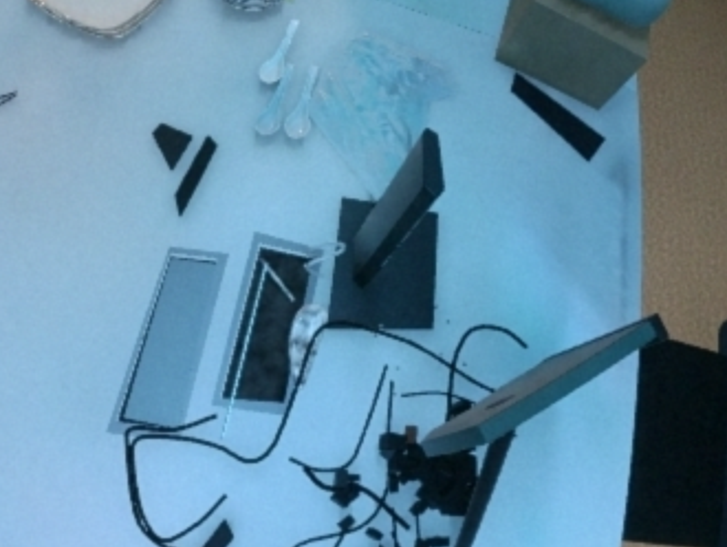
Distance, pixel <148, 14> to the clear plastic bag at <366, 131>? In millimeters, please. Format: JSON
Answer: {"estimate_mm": 437}
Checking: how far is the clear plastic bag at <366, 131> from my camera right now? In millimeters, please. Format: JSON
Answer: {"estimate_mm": 1177}
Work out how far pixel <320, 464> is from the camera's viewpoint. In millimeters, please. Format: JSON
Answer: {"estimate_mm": 981}
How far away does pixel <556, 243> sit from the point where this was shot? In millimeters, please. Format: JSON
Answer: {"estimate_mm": 1209}
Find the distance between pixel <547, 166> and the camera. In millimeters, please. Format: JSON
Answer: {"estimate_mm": 1262}
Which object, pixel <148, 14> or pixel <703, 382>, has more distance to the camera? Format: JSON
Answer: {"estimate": "pixel <703, 382>"}
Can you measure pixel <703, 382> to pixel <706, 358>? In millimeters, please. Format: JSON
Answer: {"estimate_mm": 61}
